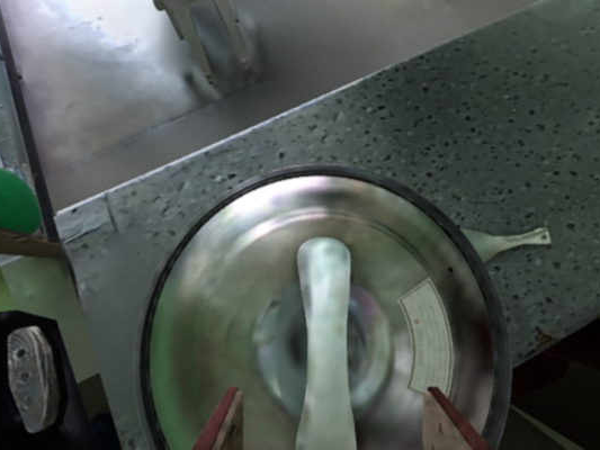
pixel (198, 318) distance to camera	19.0 cm
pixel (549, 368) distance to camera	96.2 cm
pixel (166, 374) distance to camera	19.1 cm
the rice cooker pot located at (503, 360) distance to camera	20.0 cm
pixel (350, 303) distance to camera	19.0 cm
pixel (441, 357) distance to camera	17.7 cm
